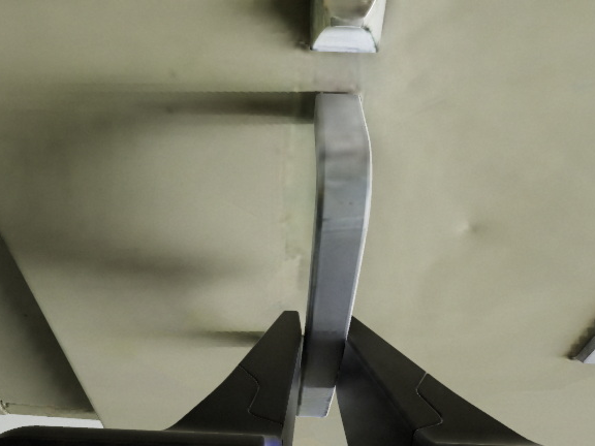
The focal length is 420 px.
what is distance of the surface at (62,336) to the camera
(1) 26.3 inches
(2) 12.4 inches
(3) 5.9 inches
(3)
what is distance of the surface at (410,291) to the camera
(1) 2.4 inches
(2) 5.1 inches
(2)
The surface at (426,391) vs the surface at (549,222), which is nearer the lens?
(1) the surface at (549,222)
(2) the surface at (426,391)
(2)
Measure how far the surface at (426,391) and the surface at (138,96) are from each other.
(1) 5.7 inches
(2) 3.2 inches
(2)
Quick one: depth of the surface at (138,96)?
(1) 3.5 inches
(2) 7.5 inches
(1)
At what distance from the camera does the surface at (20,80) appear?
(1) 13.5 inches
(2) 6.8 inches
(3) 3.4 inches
(3)
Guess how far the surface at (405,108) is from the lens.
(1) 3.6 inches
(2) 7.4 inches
(1)
